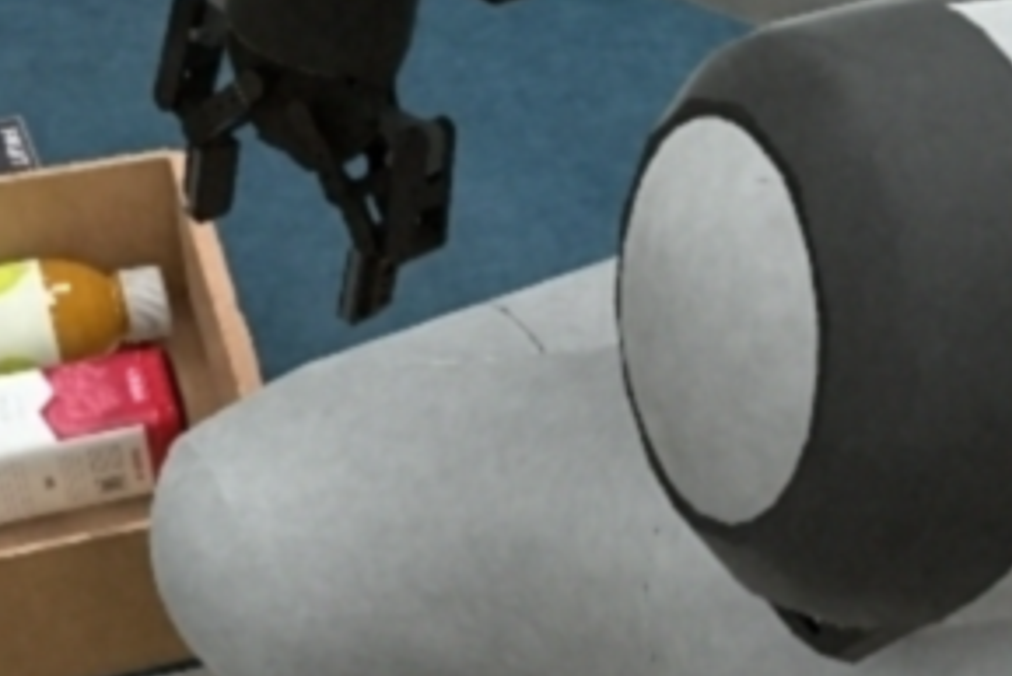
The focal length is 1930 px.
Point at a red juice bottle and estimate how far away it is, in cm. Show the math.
Pixel: (47, 467)
Opposite edges: (4, 375), (32, 514)
Apparent size = sqrt((32 - 4)**2 + (514 - 375)**2) = 142 px
Physical size ~ 7.4 cm
Depth = focal length * physical size / apparent size = 1930 * 7.4 / 142 = 100.6 cm
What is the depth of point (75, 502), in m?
1.030
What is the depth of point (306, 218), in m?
1.207
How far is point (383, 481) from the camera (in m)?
0.554
